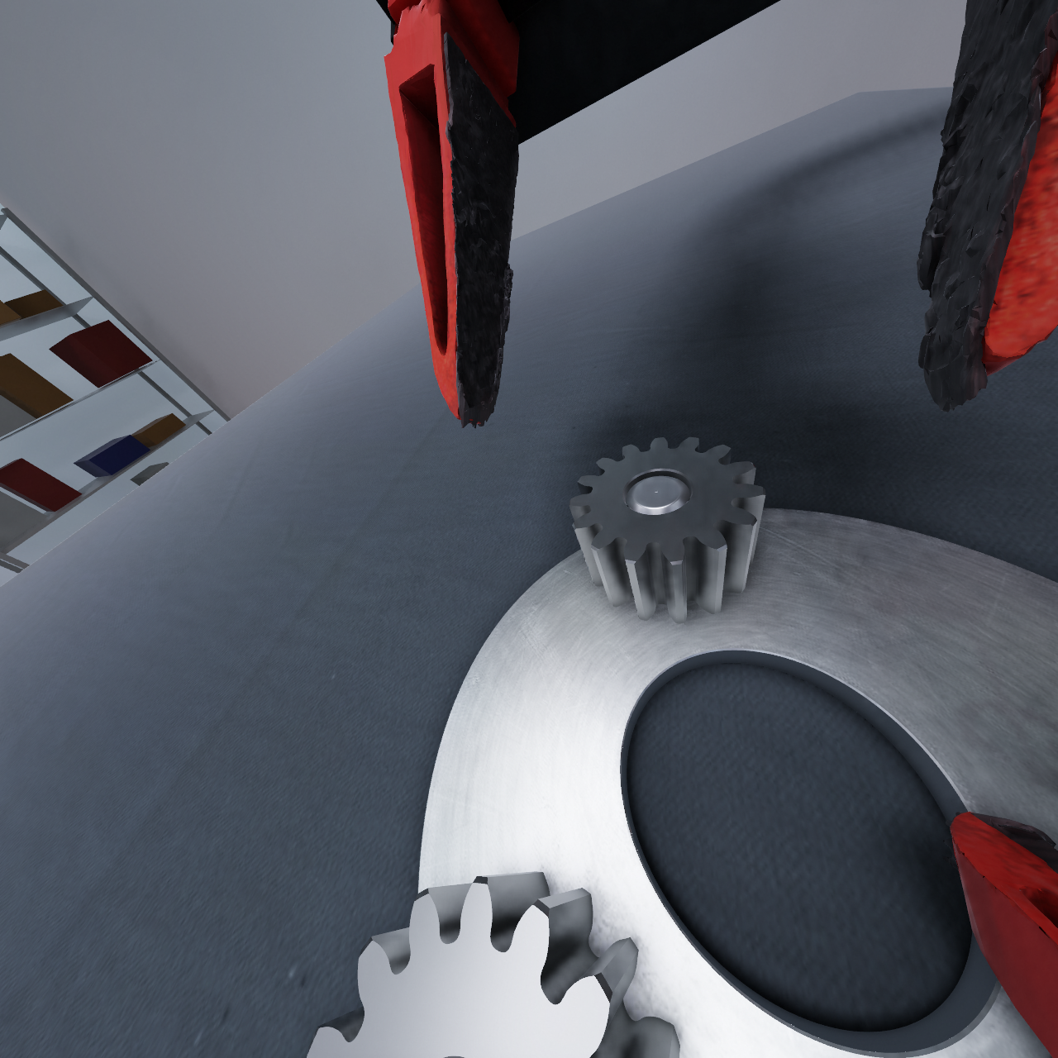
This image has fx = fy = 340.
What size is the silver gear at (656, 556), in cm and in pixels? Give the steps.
Real span ≈ 4.4 cm
Edges: (644, 620), (677, 448)
Span in pixels = √((677 − 644)² + (620 − 448)²) = 175 px
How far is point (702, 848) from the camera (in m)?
0.063
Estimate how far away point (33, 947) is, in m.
0.092
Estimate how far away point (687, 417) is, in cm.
14.9
